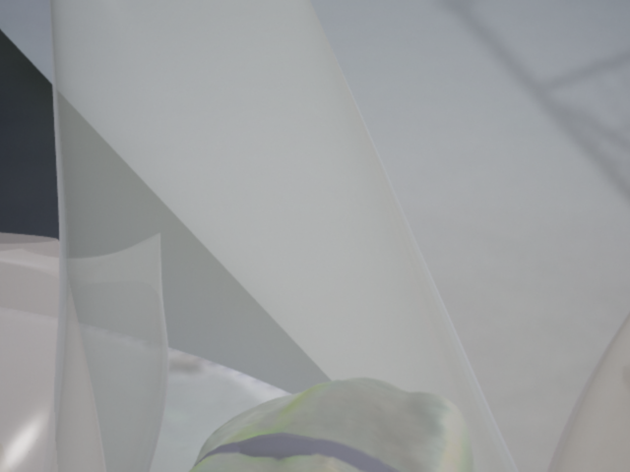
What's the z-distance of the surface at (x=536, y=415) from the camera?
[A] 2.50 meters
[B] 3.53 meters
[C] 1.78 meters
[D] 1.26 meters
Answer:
A
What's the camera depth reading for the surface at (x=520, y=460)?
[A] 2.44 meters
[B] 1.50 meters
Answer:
A
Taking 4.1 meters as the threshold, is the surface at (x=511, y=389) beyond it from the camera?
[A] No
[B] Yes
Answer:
A
